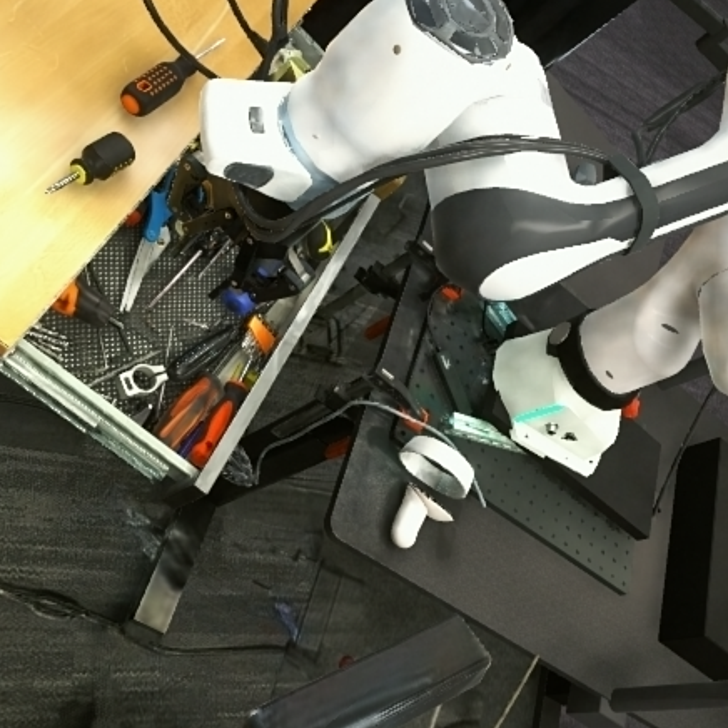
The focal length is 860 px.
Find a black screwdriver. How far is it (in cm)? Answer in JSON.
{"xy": [149, 92], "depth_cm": 81.1}
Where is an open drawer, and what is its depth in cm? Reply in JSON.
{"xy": [194, 481], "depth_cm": 82.5}
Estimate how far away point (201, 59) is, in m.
0.905
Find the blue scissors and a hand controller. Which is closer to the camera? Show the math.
Blue scissors: pixel (142, 257), depth ≈ 91.5 cm
Hand controller: pixel (444, 486), depth ≈ 107.7 cm
Depths: 91.5 < 107.7
Answer: blue scissors
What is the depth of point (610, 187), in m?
0.546
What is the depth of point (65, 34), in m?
0.810
